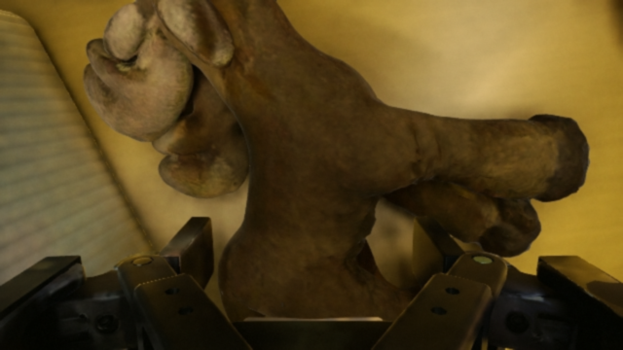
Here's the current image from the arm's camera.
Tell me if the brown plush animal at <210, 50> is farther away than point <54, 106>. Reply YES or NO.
NO.
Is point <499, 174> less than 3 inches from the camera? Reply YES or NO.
NO.
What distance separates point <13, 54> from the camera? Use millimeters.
About 173 millimeters.
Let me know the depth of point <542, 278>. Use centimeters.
About 10.2 centimeters.
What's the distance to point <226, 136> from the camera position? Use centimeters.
About 17.4 centimeters.
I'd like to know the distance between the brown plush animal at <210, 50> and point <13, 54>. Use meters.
About 0.103 meters.
